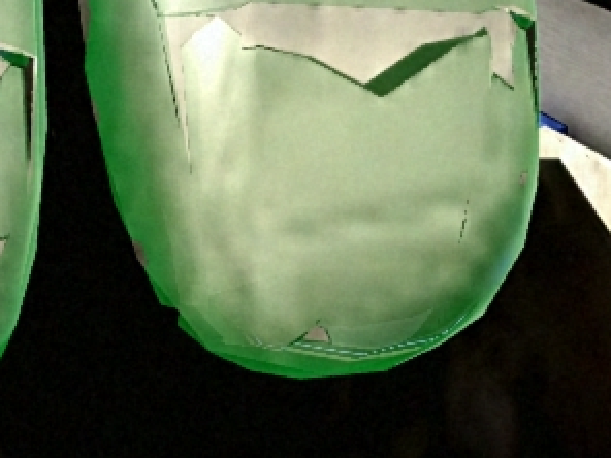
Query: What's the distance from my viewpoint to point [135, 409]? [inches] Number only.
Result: 3.6
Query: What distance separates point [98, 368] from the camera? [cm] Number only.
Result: 9.4
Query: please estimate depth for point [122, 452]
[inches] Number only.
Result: 3.6
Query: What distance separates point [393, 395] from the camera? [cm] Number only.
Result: 9.7
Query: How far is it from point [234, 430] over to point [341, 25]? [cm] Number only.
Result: 3.4
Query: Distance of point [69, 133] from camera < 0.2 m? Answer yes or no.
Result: Yes
